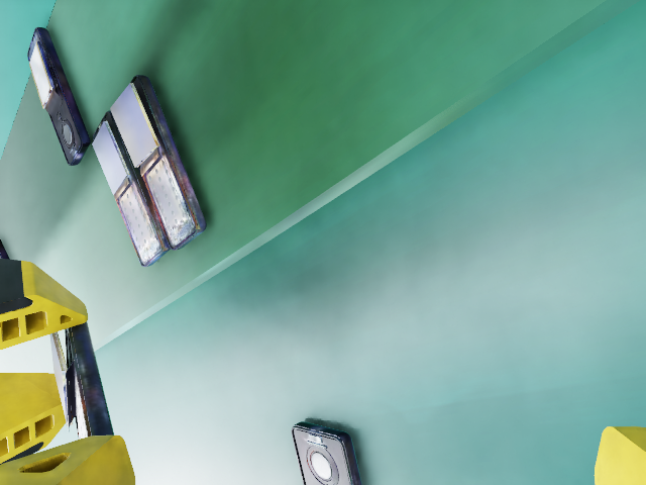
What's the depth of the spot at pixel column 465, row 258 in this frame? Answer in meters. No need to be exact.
About 0.22 m from the camera.

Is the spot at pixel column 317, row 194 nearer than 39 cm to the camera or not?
yep

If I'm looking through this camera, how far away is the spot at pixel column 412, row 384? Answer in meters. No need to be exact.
It's 0.26 m away.

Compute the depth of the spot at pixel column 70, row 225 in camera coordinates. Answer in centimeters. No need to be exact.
The spot at pixel column 70, row 225 sits about 54 cm away.

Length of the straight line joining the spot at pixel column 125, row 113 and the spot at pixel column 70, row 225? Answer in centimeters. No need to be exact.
I'd say 23 cm.

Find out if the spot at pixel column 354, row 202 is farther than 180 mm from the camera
yep

